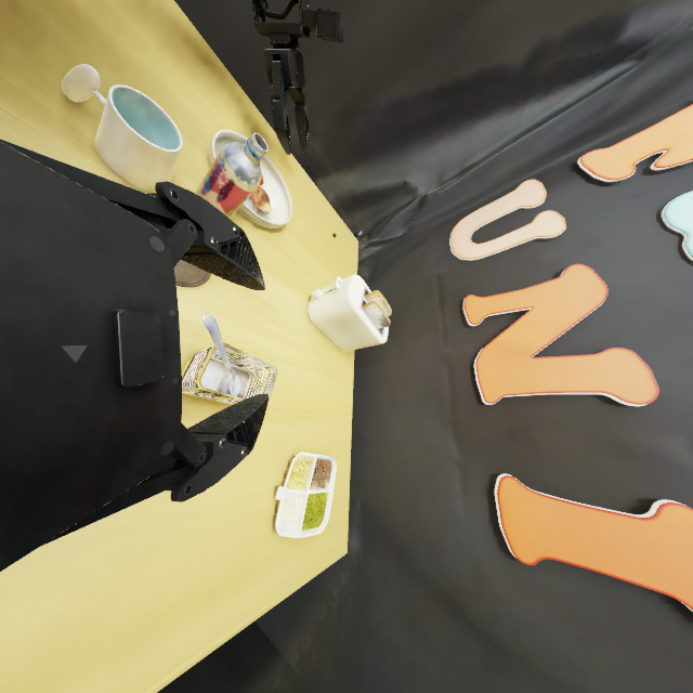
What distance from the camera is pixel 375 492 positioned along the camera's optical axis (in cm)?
66.5

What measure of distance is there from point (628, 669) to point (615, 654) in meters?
0.016

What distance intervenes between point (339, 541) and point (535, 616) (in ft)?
1.415

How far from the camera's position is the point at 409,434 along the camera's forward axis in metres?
0.655

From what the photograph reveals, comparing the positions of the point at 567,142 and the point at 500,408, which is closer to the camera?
the point at 500,408

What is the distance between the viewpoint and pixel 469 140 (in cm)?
97.9

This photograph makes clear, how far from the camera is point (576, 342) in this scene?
0.490m

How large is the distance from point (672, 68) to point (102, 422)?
4.940 ft

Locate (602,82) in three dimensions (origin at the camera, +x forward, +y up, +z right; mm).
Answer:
(757, 998, 969)

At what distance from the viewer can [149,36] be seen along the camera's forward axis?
388 mm

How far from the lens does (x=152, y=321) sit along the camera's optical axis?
60 millimetres

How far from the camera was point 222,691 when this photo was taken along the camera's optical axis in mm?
613

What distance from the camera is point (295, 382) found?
0.527m

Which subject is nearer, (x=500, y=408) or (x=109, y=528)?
(x=109, y=528)

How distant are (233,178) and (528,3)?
1341mm

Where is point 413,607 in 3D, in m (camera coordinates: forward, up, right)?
(0.517, -0.676, 0.172)

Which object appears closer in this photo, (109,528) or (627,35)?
(109,528)
